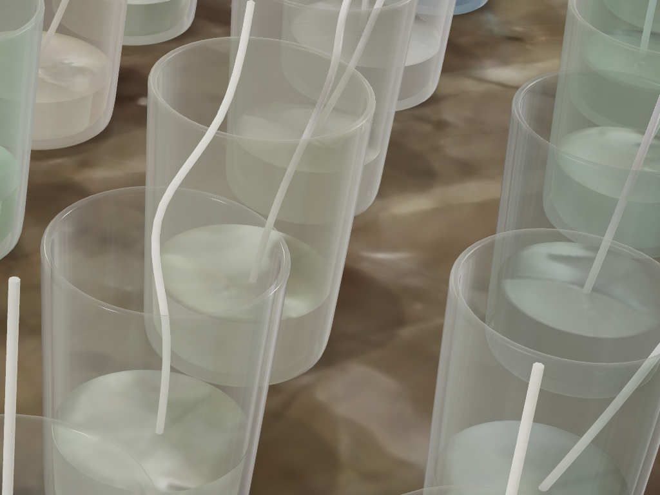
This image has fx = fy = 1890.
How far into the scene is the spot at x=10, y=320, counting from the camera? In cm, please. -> 31.2 cm
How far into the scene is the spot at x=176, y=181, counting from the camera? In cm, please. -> 42.5 cm
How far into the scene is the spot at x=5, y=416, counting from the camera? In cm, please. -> 32.3 cm
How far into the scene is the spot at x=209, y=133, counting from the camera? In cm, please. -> 42.8 cm
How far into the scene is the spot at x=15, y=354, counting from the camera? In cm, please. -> 31.6 cm
